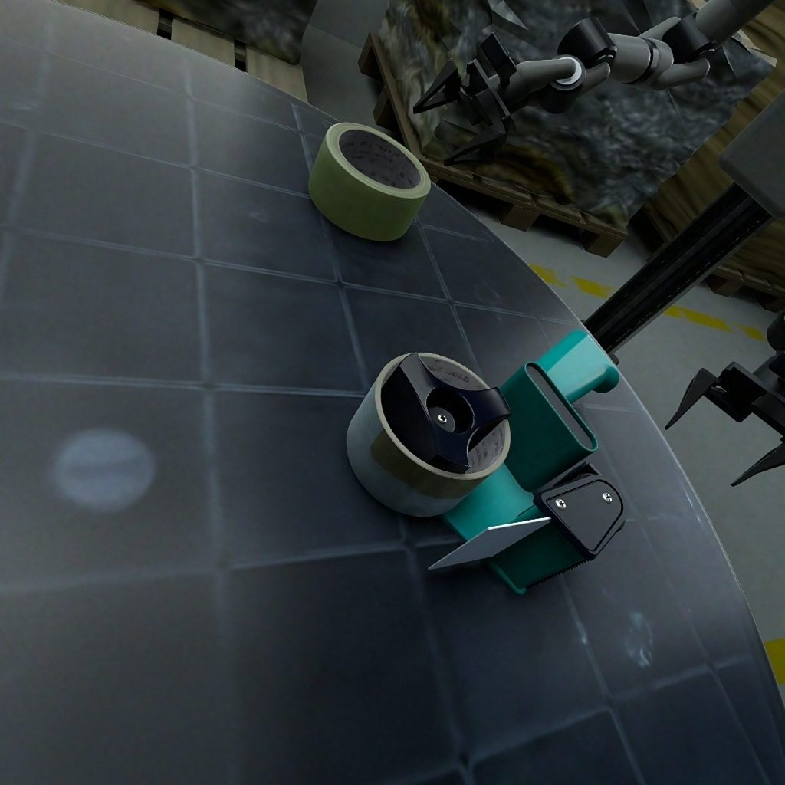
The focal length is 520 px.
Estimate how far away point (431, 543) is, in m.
0.299
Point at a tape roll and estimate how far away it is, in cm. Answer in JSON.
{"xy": [402, 494], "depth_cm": 28.3}
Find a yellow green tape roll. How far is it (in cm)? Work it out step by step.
Location: (382, 192)
Opposite edges: (316, 158), (419, 209)
Size in the image = √((419 - 316)² + (209 - 158)²) = 115 px
Physical size ≈ 9.4 cm
Depth = focal length × physical size / size in the image = 520 × 9.4 / 115 = 42.5 cm
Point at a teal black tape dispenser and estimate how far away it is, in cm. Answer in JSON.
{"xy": [538, 426], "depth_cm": 32.8}
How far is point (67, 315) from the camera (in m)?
0.280
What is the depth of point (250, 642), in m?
0.229
